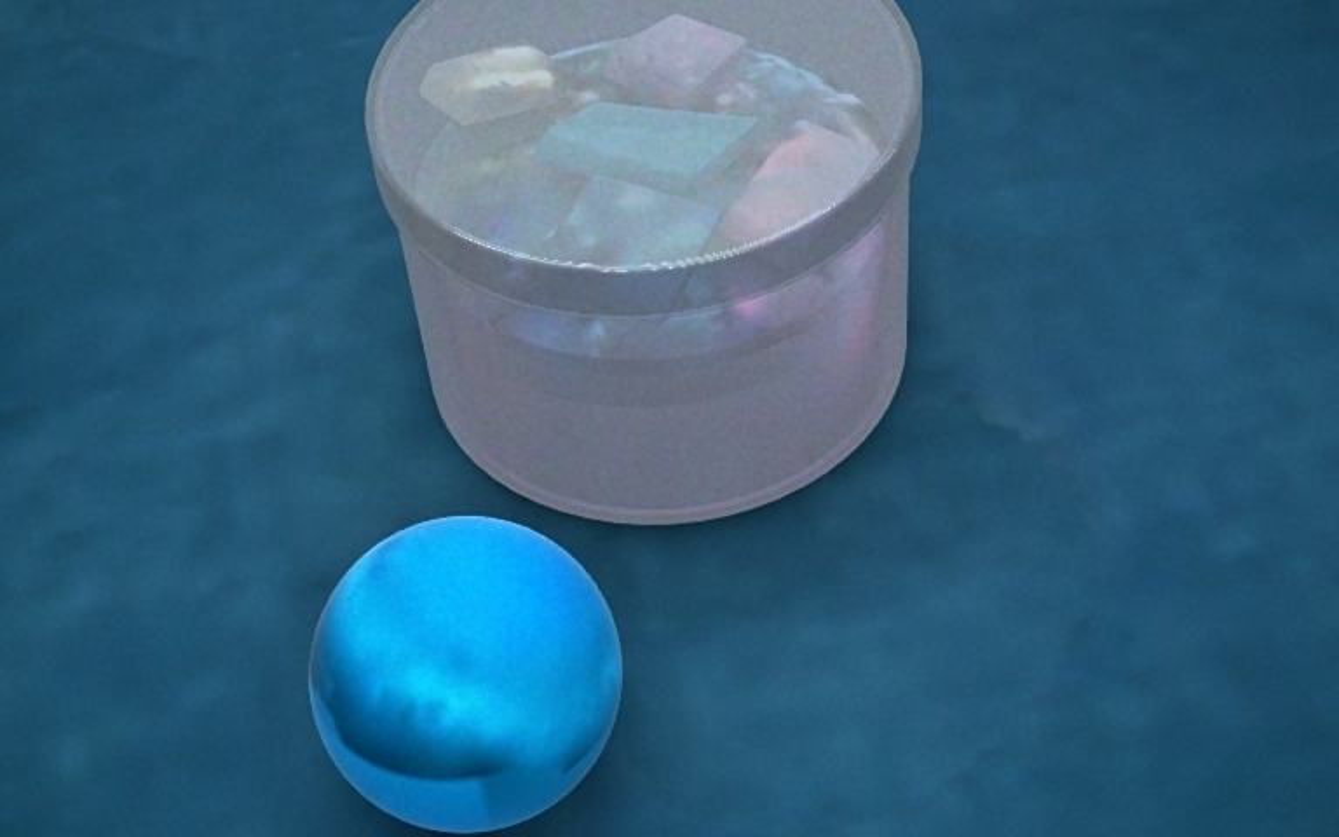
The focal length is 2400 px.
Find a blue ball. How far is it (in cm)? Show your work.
Position in the image: (435, 734)
Edges: (353, 786), (576, 562)
Size in pixels = √((576 - 353)² + (786 - 562)²) = 316 px
Real size ≈ 5.1 cm
Depth = focal length × real size / size in pixels = 2400 × 5.1 / 316 = 38.7 cm
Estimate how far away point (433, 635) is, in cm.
37.4
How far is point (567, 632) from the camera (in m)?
0.38
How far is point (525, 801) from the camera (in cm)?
38.4
